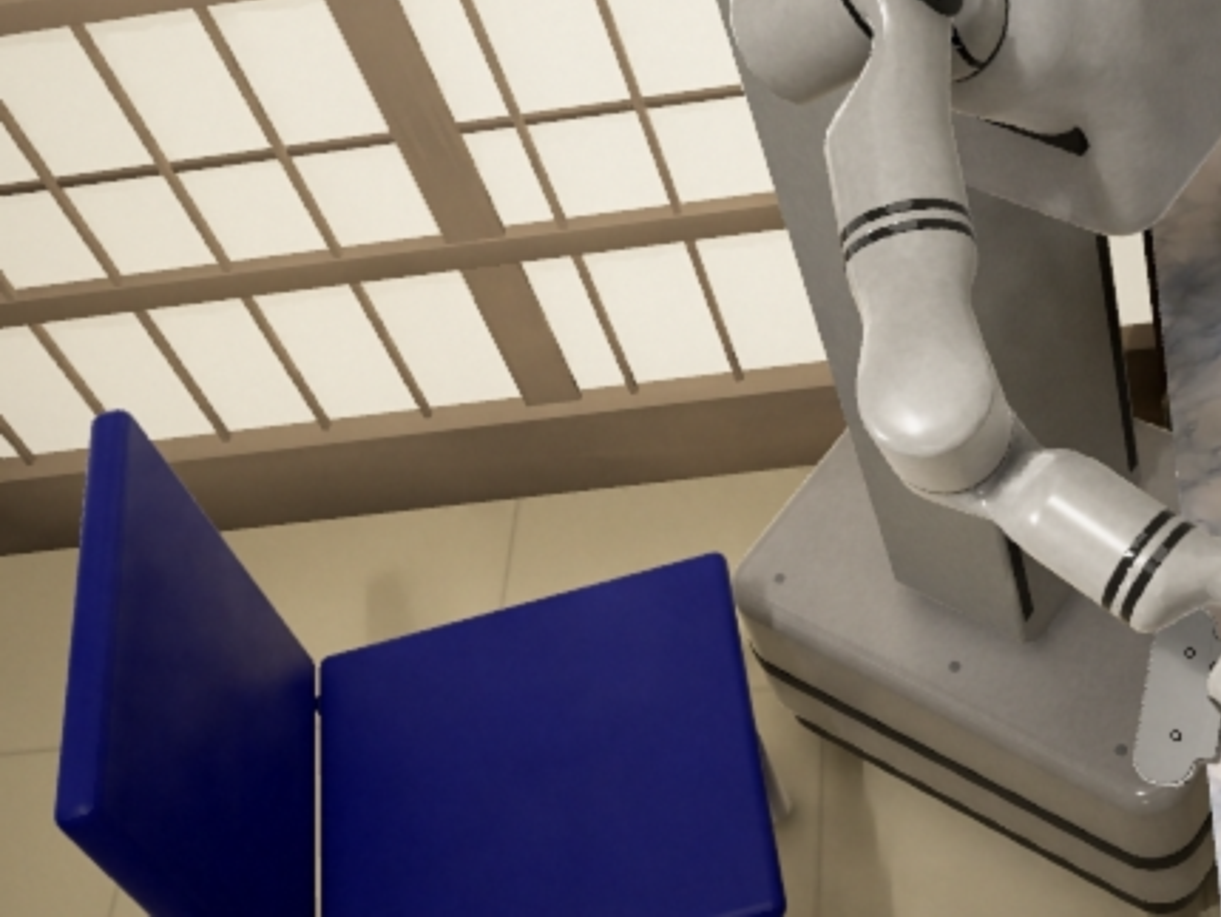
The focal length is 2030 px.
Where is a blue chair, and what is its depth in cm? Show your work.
Position in the image: (191, 731)
Edge pixels: (68, 656), (755, 721)
Span in pixels = sqrt((755 - 68)^2 + (721 - 656)^2) = 690 px
Physical span: about 58.6 cm
Depth = focal length * physical span / span in pixels = 2030 * 58.6 / 690 = 172.4 cm
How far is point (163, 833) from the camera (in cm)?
148.1
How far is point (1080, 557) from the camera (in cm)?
97.9
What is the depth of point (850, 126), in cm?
106.5
